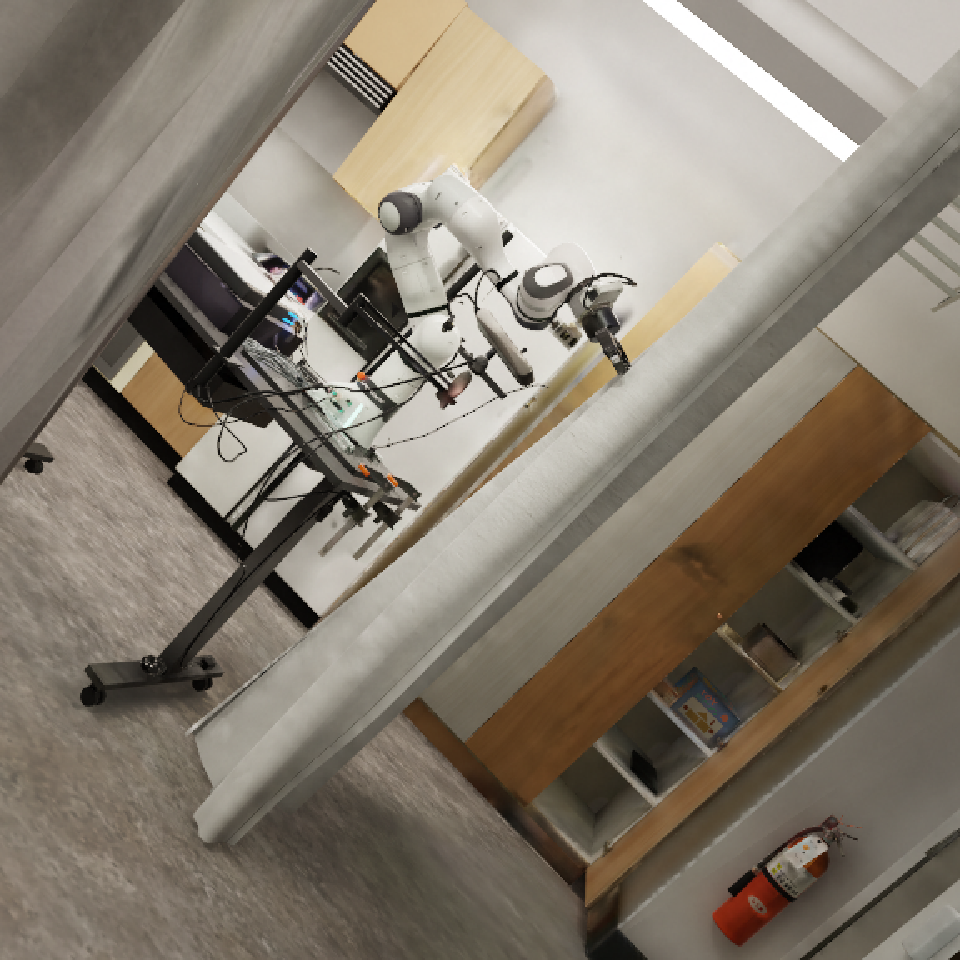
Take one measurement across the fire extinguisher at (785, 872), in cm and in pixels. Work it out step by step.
True size ≈ 49.9 cm
Opposite edges: (720, 929), (838, 828)
Size in the image = √((838 - 720)² + (929 - 828)²) = 155 px
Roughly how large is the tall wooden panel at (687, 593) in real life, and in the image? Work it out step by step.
True size ≈ 201.3 cm
Opposite edges: (495, 776), (894, 397)
Size in the image = √((894 - 495)² + (776 - 397)²) = 550 px
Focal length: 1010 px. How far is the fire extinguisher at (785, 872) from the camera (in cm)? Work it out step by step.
Depth = focal length × true size / size in the image = 1010 × 49.9 / 155 = 325.2 cm
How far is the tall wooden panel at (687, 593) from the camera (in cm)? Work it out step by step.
Depth = focal length × true size / size in the image = 1010 × 201.3 / 550 = 369.7 cm
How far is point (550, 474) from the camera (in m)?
2.19
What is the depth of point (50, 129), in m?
0.85
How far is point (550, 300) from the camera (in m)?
2.23
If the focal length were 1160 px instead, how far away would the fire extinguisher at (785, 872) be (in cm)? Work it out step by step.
Depth = focal length × true size / size in the image = 1160 × 49.9 / 155 = 373.4 cm
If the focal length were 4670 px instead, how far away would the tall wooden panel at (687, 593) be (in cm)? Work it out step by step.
Depth = focal length × true size / size in the image = 4670 × 201.3 / 550 = 1709.2 cm
